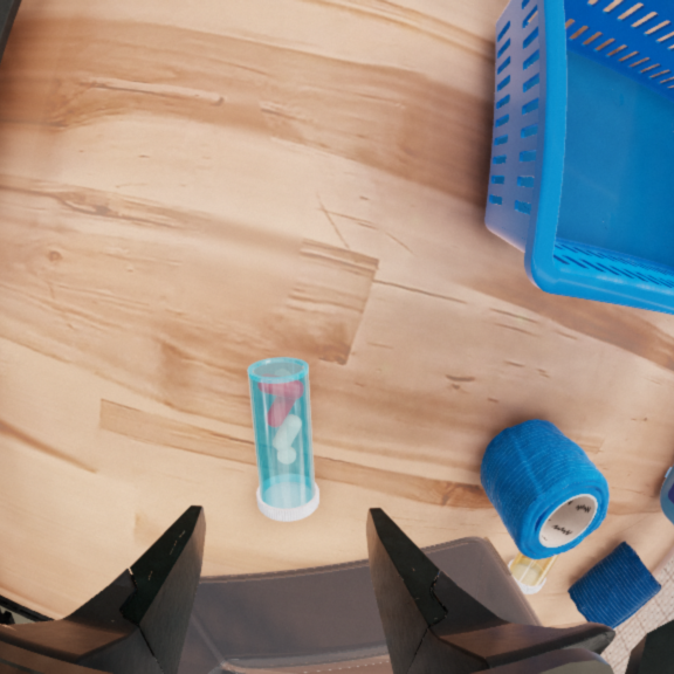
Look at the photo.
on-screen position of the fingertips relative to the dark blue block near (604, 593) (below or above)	Above.
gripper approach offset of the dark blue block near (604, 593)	2.2 centimeters.
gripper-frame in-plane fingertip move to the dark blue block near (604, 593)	Right by 20.4 centimeters, down by 12.3 centimeters.
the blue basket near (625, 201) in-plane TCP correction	Right by 14.9 centimeters, up by 10.4 centimeters.
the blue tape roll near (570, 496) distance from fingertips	10.9 centimeters.
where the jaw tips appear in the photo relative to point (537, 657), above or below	Above.
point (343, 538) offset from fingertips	Right by 2.9 centimeters, down by 6.9 centimeters, forward by 5.6 centimeters.
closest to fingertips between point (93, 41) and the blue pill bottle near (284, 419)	The blue pill bottle near (284, 419).
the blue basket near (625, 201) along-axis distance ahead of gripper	5.5 centimeters.
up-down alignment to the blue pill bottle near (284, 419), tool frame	Up by 1.6 centimeters.
